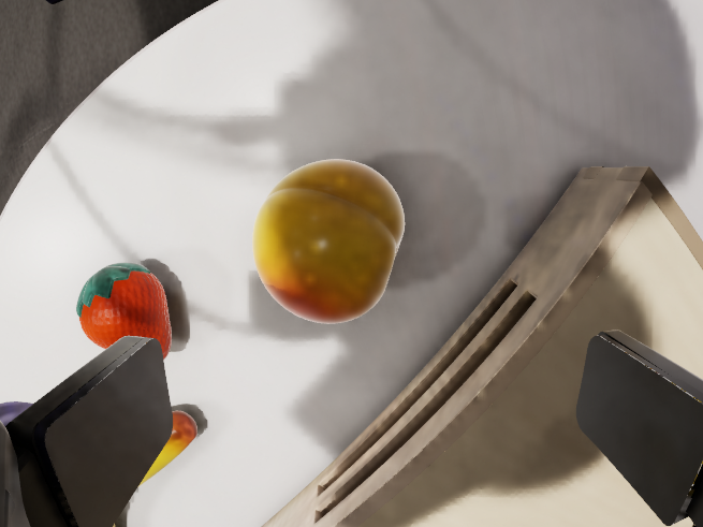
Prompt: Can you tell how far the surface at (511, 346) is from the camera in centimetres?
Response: That's 14.7 cm.

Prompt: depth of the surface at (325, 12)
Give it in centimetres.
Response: Close to 16.7 cm.

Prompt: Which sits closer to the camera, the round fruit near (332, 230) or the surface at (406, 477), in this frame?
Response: The round fruit near (332, 230) is nearer the lens.

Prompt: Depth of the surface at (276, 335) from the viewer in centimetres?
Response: Close to 19.8 cm.

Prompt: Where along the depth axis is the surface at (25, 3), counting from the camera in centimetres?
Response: Around 78.3 cm.

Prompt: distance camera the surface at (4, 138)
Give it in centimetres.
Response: The camera is 87.0 cm from the surface at (4, 138).

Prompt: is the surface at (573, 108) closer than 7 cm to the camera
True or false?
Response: false

